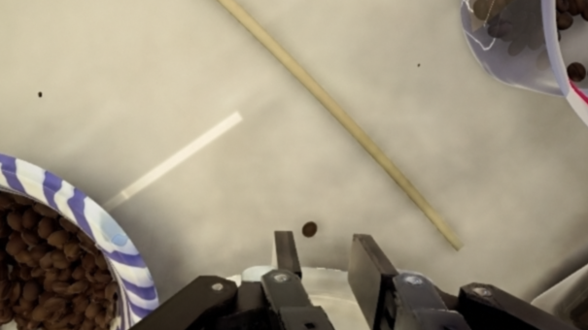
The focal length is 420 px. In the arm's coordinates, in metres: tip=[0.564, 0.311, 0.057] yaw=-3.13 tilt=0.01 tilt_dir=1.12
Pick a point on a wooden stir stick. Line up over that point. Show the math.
Wooden stir stick: at (246, 20)
Spot straight below the gripper: (304, 212)
Gap right in the picture: about -0.033 m
Gap up in the picture: about 0.087 m
Picture right, in the arm's axes = (cos(yaw), sin(yaw)) = (cos(-3.13), sin(-3.13)) = (-1.000, -0.012)
Picture up, in the arm's axes = (-sin(yaw), cos(yaw)) = (0.012, -1.000)
Move = gap right * picture right + gap up * picture up = -0.033 * (-1.000, -0.012) + 0.087 * (0.012, -1.000) = (0.034, -0.087) m
Target = tip + move = (0.564, 0.311) + (0.034, -0.087) = (0.598, 0.224) m
Distance to move = sqrt(0.034^2 + (-0.087)^2) = 0.093 m
Lined up to begin with (within 0.02 m)? 0.093 >= 0.02, so no
